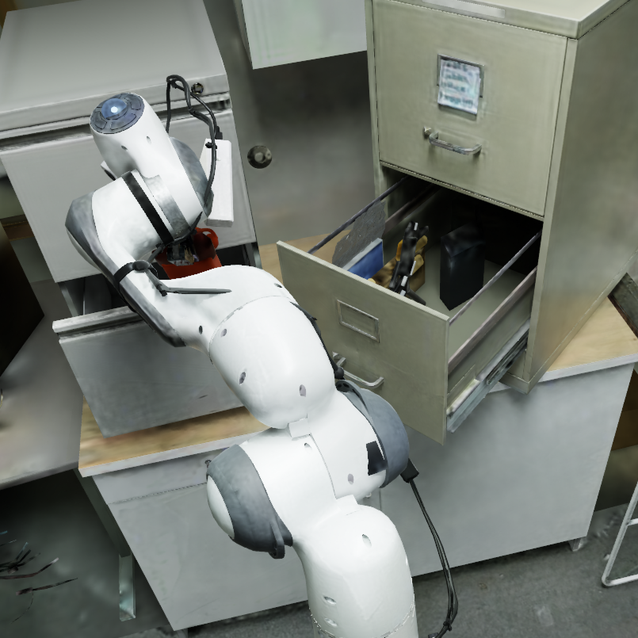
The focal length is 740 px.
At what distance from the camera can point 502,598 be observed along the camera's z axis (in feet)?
6.93

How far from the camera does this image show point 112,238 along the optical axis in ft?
2.87

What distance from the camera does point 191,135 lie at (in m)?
1.25

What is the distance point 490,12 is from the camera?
108.8cm

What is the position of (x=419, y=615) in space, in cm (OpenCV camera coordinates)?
(29.1, 85.9, 210.3)

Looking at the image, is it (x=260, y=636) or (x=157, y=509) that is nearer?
(x=157, y=509)

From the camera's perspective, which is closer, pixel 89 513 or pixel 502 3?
pixel 502 3

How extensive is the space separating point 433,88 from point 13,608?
197.1cm

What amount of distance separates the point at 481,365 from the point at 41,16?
1.08 m

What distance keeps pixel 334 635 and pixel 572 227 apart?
0.89 metres

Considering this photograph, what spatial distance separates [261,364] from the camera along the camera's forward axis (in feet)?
2.31

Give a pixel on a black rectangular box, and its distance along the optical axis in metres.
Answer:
[454,268], 1.465 metres

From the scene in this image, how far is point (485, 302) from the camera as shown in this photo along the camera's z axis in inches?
60.75

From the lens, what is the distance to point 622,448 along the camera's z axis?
245.3cm

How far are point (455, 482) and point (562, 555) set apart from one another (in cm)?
63.7

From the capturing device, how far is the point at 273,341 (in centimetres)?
71.3

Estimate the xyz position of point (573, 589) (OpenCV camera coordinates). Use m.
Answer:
(0.746, 0.793, 2.111)

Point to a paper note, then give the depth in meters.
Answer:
[452,77], 1.196 meters

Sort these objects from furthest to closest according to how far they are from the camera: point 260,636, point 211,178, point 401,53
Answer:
point 260,636 → point 401,53 → point 211,178
